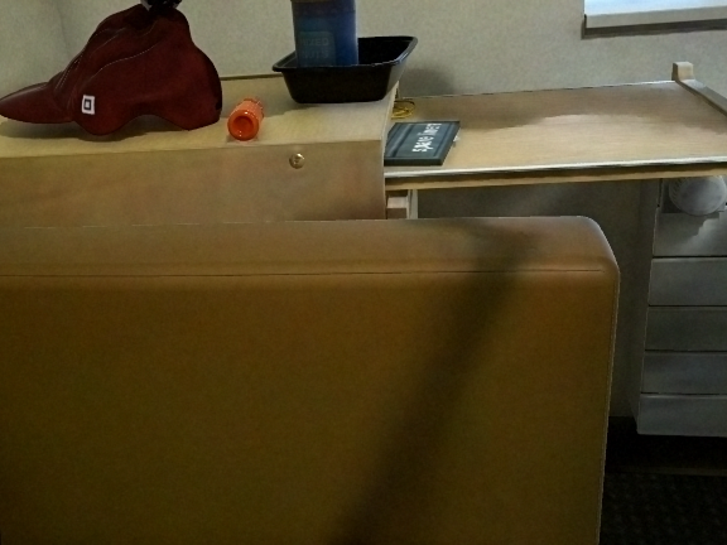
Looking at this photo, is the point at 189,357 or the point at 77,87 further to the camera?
the point at 77,87

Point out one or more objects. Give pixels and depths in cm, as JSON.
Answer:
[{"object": "black tray", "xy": [372, 61], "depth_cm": 102.8}, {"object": "dark red cap", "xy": [129, 82], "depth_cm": 77.6}]

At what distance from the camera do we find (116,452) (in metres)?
0.635

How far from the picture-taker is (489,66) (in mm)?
1132

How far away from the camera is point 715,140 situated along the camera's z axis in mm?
767

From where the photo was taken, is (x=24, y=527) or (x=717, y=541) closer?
(x=24, y=527)

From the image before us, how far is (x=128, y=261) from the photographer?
0.575 metres

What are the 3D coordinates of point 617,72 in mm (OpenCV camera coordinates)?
(360, -284, 1115)

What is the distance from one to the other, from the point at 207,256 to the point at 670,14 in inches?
31.29

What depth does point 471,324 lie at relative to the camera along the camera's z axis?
1.777 ft

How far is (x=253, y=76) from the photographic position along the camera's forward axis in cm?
106.4

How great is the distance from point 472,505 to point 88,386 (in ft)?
1.051

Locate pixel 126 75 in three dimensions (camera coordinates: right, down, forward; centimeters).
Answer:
(-24.3, -20.3, 77.7)

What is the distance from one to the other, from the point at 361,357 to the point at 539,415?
0.136 m

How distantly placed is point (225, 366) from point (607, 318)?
27.9 centimetres

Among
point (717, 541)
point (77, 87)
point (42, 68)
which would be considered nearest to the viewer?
point (77, 87)

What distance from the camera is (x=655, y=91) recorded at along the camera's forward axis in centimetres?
97.8

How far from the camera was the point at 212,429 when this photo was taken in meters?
0.612
